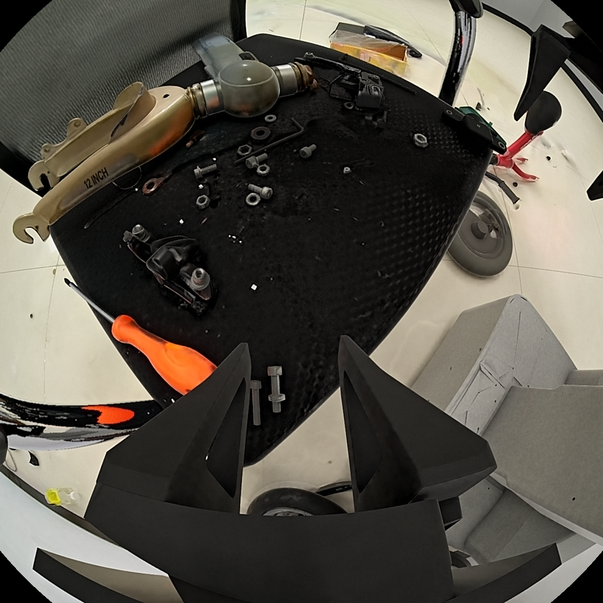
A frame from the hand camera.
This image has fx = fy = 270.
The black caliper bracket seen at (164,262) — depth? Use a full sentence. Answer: Relative to the camera, the black caliper bracket seen at (164,262) sits at a depth of 17.0 centimetres.
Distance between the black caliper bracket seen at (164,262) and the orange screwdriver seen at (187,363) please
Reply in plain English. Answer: Straight-line distance, the black caliper bracket seen at (164,262) to the orange screwdriver seen at (187,363): 7.2 centimetres.
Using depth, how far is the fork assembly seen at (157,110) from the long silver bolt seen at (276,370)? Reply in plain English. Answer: Straight-line distance, the fork assembly seen at (157,110) to the long silver bolt seen at (276,370): 25.2 centimetres.
